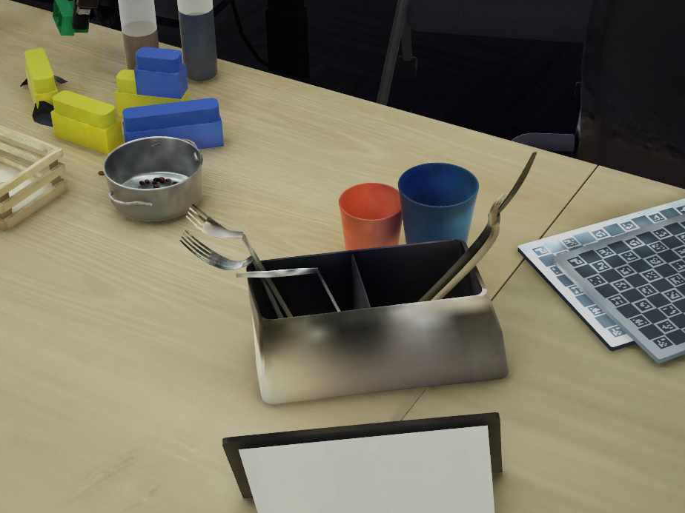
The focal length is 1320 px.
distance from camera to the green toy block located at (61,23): 185cm
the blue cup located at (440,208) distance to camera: 140cm
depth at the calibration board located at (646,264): 149cm
